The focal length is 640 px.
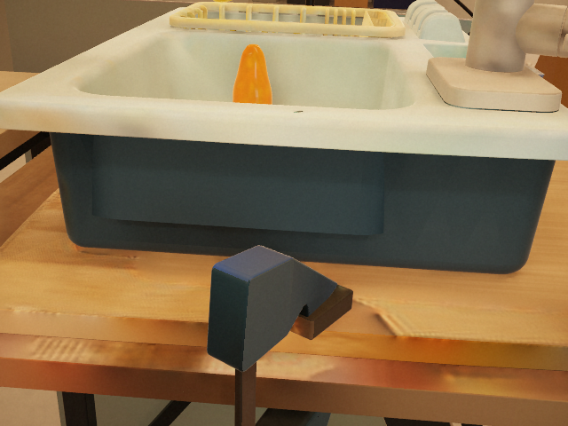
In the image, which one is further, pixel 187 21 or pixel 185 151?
pixel 187 21

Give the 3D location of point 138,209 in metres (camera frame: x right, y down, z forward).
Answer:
(-0.070, -0.002, 0.306)

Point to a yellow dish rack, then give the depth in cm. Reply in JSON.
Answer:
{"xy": [386, 22], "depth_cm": 53.6}

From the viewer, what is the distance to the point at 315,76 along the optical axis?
0.48m

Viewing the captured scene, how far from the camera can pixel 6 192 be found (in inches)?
16.72

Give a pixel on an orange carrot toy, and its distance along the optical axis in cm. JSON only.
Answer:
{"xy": [256, 71], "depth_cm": 43.8}

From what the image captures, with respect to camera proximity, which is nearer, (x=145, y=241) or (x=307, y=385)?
(x=307, y=385)

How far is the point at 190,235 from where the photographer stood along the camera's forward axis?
31.4cm

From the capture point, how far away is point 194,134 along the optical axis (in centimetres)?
26.9

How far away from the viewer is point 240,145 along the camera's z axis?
28.9 centimetres

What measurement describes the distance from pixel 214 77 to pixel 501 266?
26.9cm

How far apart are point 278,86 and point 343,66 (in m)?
0.05

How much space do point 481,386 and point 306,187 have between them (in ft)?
0.37

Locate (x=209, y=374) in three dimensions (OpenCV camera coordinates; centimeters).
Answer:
(-3.0, 6.6, 25.9)

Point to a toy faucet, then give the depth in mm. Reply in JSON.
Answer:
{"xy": [507, 97], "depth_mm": 286}

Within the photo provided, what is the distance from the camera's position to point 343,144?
0.871 ft

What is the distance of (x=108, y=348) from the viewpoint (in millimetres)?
272

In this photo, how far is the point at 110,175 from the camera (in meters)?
0.30

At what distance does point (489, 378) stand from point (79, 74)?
24.2 cm

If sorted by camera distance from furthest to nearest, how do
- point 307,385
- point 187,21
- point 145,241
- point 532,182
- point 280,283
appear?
point 187,21 → point 145,241 → point 532,182 → point 307,385 → point 280,283
